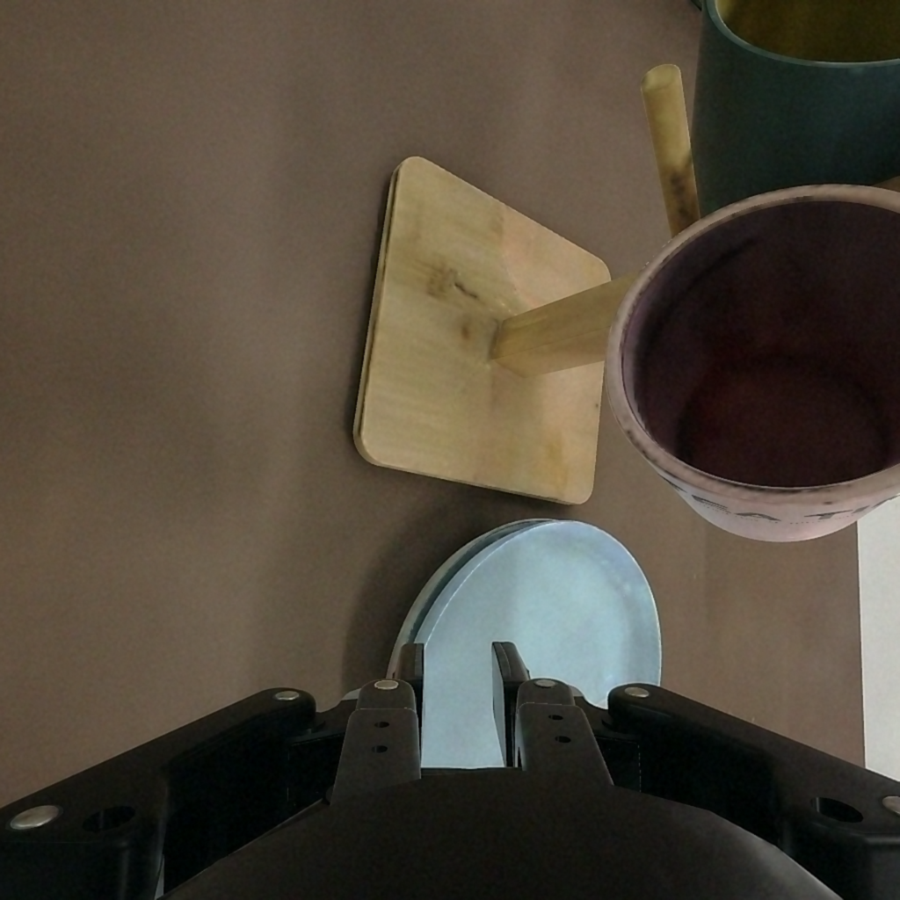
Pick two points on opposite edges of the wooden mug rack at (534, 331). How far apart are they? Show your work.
Real size ~ 15.9 cm
Edges: (462, 483), (518, 212)
Apparent size = sqrt((518 - 462)**2 + (483 - 212)**2) = 277 px
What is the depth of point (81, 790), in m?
0.082
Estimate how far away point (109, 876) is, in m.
0.070
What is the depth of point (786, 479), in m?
0.206
